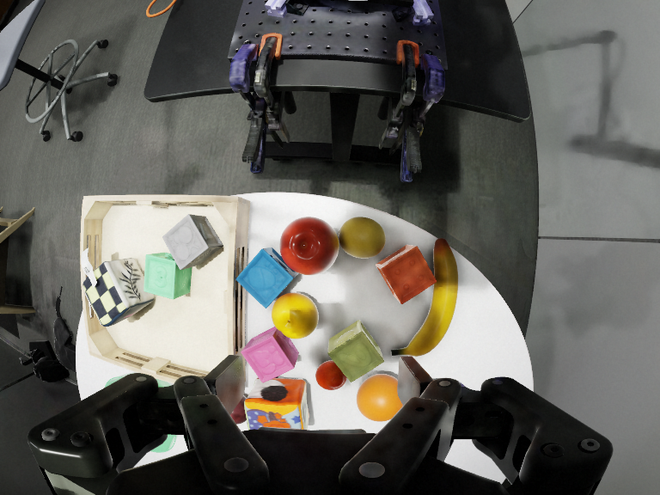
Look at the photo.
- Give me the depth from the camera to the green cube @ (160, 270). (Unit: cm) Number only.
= 35.0
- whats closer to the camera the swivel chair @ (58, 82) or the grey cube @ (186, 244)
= grey cube
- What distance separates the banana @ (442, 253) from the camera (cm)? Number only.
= 36.8
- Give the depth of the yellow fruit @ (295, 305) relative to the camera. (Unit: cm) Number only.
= 34.8
